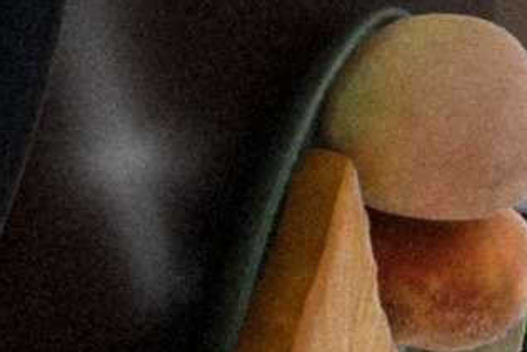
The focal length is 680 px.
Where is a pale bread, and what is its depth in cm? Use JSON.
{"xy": [469, 129], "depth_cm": 18.7}
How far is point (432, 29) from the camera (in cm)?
20.0
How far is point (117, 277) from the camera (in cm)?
13.6
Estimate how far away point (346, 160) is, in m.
0.180
